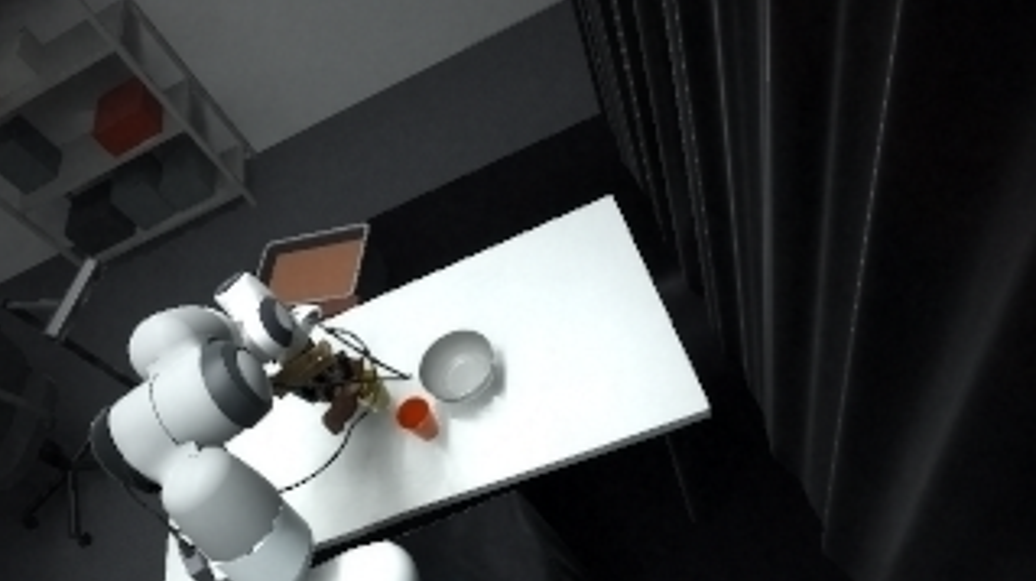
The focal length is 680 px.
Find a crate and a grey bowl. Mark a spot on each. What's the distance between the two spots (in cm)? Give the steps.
Crate: pixel (368, 258), depth ≈ 268.6 cm
Grey bowl: pixel (443, 374), depth ≈ 152.6 cm
Difference across the image ≈ 55.0 cm
Depth difference = 268.6 − 152.6 = 116.0 cm
Total distance = √(difference across the image² + depth difference²) = √(55.0² + 116.0²) = 128.4 cm
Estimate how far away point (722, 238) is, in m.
1.62
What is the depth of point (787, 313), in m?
1.27
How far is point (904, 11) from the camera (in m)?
0.57
